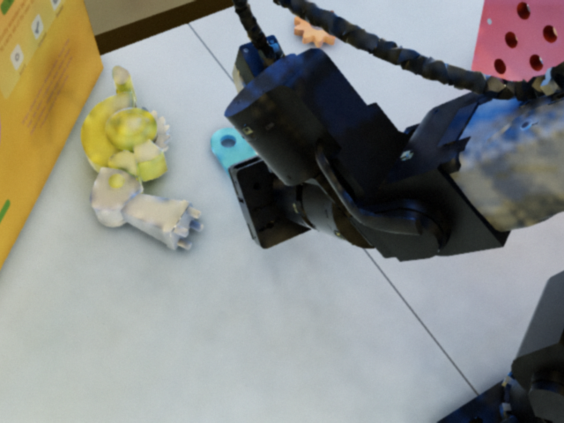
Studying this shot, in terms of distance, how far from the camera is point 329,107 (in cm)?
38.6

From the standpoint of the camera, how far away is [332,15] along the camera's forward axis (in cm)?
34.0

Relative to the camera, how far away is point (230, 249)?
23.83 inches

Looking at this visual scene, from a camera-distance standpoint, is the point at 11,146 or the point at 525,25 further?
the point at 525,25

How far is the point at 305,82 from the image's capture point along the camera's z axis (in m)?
0.378

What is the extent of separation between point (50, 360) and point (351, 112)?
0.318 m

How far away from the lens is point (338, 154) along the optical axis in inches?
15.15

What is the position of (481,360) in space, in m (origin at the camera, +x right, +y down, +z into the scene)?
(0.163, 0.122, 0.560)

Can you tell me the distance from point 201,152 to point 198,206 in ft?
0.208

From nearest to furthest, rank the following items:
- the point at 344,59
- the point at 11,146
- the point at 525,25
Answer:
the point at 11,146
the point at 525,25
the point at 344,59

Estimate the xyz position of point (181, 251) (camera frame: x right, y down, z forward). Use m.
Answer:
(-0.087, 0.035, 0.602)

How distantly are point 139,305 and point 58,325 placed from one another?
0.066m

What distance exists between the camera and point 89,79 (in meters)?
0.689

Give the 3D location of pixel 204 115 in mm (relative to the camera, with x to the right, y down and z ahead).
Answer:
(-77, -96, 688)

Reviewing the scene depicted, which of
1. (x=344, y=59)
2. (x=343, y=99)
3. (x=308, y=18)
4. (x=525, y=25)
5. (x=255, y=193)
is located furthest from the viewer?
(x=344, y=59)

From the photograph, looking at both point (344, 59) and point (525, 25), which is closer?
point (525, 25)

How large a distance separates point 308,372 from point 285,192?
15.4 cm

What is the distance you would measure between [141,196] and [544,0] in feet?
1.280

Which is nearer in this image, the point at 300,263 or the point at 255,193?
the point at 255,193

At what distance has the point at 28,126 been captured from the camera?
58.8 centimetres

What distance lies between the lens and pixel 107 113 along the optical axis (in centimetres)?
63.8

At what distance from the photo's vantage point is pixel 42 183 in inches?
24.79

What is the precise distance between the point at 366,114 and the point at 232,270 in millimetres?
239
